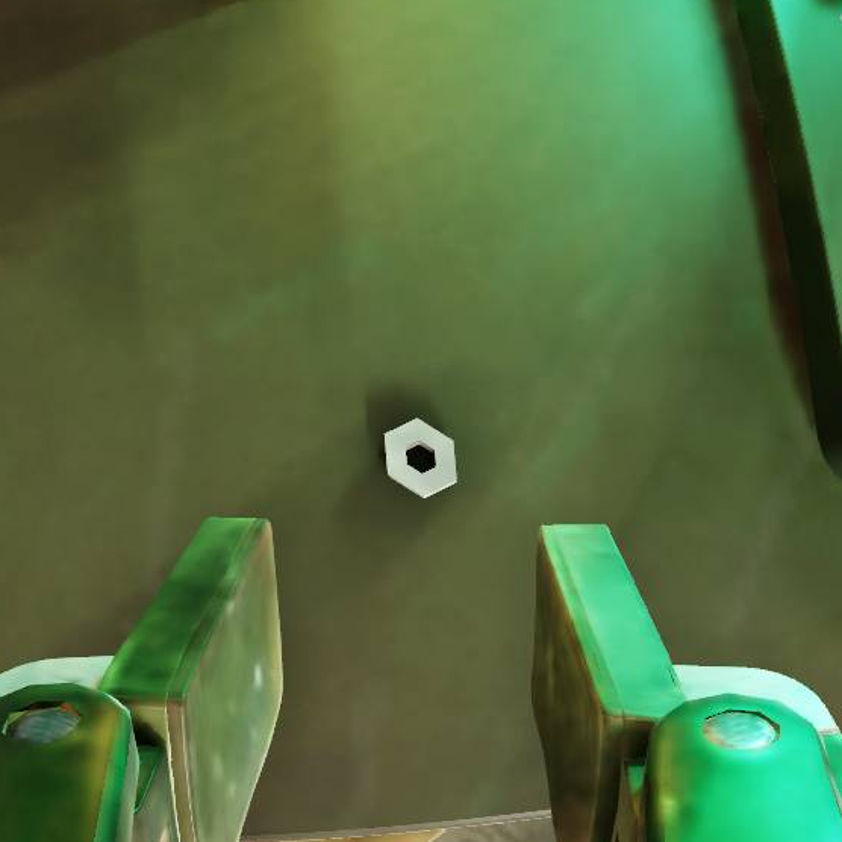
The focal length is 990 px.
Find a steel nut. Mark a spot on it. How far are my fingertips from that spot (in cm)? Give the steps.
Where the fingertips would meet: at (404, 609), depth: about 10.4 cm
Steel nut: at (417, 482), depth: about 14.6 cm
Forward = object depth - fingertip depth = 14.6 - 10.4 = 4.2 cm
Right of the fingertips: about 0.0 cm
Down from the fingertips: about -1.0 cm
Straight-line distance = sqrt(forward^2 + right^2 + down^2) = sqrt(4.2^2 + 0.0^2 + (-1.0)^2) = 4.3 cm
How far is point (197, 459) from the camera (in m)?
0.152
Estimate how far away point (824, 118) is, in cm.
14.7
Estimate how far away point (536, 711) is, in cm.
10.1
